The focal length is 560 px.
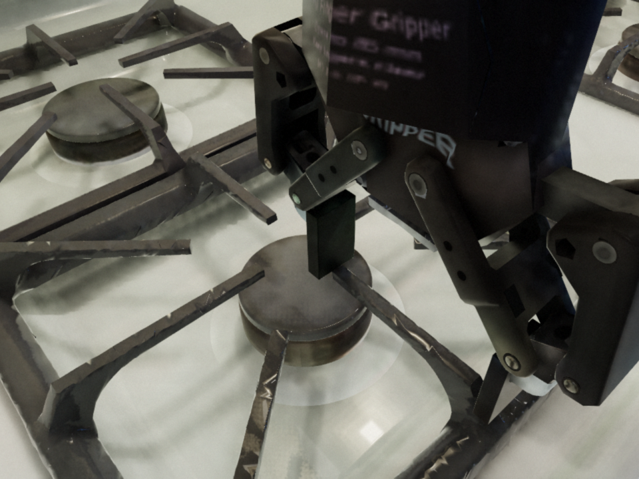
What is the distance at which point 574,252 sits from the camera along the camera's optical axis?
0.427ft

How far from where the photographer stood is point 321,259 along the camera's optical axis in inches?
9.42

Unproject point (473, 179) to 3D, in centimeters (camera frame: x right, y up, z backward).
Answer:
(4.0, 1.6, -14.3)

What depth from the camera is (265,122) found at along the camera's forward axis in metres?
0.210

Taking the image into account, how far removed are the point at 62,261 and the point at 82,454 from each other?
115 mm

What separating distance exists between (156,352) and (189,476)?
70 mm

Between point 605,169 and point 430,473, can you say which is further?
point 605,169

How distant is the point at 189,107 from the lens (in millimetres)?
462

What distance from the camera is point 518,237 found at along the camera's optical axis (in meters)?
0.172

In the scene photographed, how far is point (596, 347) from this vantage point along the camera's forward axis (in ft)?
0.442

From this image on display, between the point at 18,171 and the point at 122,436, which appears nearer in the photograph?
the point at 122,436

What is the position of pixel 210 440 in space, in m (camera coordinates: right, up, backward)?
(-0.048, -0.089, -0.254)

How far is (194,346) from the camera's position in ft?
0.957

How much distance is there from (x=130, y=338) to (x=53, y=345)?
0.080 meters

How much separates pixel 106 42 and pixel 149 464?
37.6cm

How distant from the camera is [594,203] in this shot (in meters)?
0.126

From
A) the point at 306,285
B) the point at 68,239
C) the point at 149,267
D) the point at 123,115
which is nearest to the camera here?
the point at 306,285

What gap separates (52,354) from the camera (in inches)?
10.84

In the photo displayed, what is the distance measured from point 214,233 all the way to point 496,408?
0.214 m

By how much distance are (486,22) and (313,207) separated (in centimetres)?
12.7

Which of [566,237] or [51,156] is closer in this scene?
[566,237]

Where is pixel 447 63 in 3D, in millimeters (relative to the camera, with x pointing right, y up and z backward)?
(26, 36, -113)

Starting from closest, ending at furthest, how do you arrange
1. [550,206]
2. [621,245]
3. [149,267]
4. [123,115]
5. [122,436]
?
[621,245], [550,206], [122,436], [149,267], [123,115]
